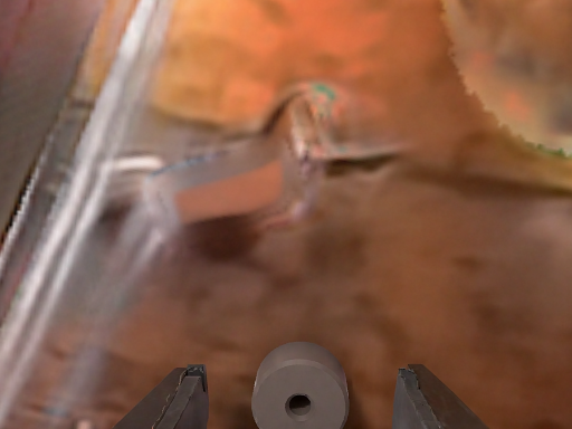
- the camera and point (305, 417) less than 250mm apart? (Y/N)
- Y
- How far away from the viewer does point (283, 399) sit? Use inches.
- Maybe 4.0in.
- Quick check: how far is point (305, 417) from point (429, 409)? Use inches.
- My estimate is 1.3in.
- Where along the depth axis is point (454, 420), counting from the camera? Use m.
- The camera is 0.073m from point (454, 420).
